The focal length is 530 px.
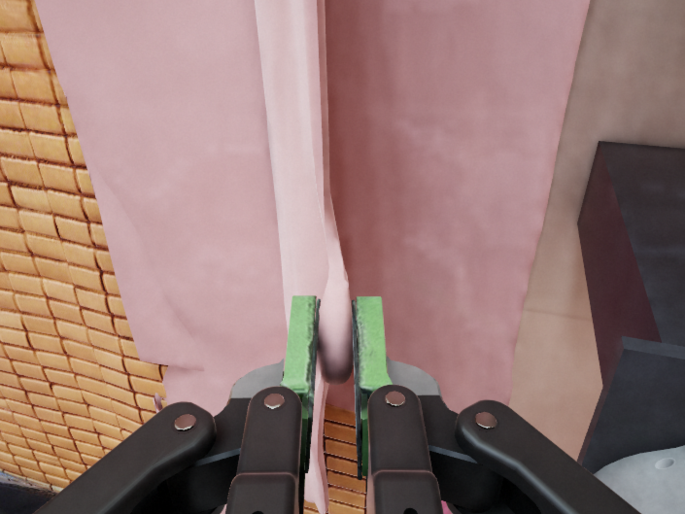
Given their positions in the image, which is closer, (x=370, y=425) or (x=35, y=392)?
(x=370, y=425)

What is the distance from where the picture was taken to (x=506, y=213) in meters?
0.289

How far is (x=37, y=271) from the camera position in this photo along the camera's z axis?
44.7 cm

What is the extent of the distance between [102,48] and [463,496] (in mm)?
294

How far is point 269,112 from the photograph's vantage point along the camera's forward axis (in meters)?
0.253

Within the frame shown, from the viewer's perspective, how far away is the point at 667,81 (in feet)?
2.277

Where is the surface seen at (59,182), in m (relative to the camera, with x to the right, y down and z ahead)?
(-0.205, -0.054, 0.384)

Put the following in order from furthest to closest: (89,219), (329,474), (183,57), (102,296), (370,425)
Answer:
(329,474), (102,296), (89,219), (183,57), (370,425)

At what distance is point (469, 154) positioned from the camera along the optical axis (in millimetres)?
277

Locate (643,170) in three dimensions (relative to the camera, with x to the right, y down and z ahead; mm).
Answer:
(380, -109, 667)

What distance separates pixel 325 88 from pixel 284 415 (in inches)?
3.10

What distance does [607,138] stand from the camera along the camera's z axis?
2.469ft

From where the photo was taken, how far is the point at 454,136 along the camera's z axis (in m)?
0.274

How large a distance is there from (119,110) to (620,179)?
0.577m

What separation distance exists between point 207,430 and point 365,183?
8.35 inches

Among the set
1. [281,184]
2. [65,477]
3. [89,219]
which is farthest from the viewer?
[65,477]

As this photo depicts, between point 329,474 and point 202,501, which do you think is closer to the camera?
point 202,501

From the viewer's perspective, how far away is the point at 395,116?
276 millimetres

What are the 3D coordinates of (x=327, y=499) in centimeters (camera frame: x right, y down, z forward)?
(-0.6, 10.6, 23.3)

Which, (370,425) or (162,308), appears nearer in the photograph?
(370,425)

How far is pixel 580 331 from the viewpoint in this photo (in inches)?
36.67

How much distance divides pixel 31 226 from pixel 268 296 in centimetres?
21.9

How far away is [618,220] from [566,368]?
48.4 centimetres
